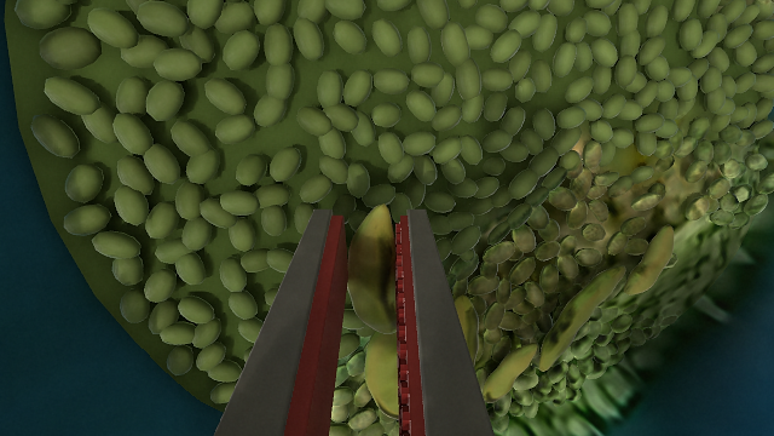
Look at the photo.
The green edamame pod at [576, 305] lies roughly 4.0 inches from the fingertips.
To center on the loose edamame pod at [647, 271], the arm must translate right.
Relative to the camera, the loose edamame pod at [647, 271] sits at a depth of 6.2 inches.
